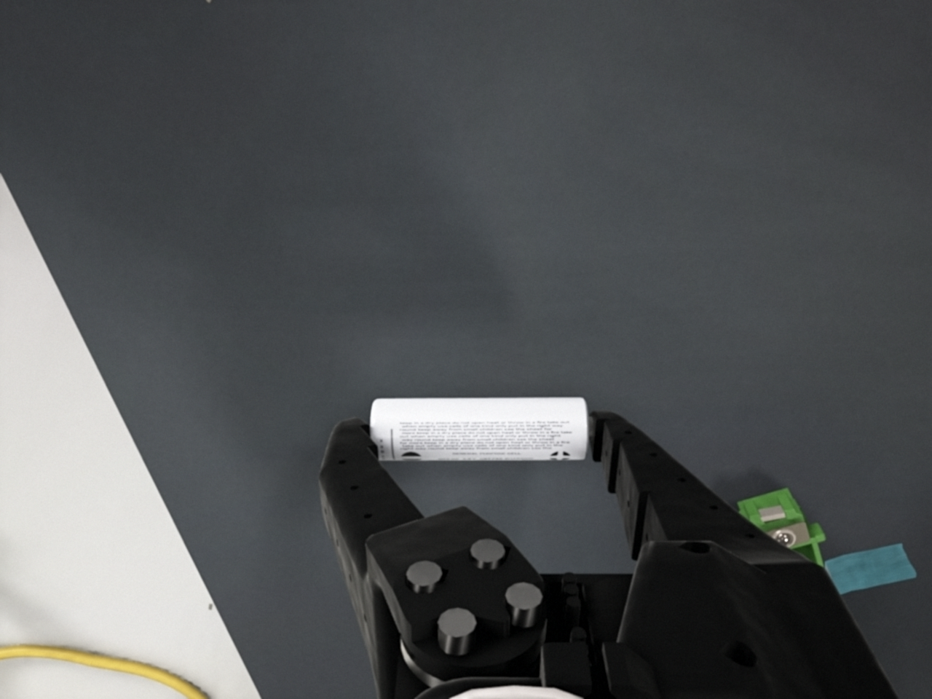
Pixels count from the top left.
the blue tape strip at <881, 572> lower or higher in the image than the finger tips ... lower
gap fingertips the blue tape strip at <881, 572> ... 14.1 centimetres
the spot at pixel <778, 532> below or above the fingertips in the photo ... below
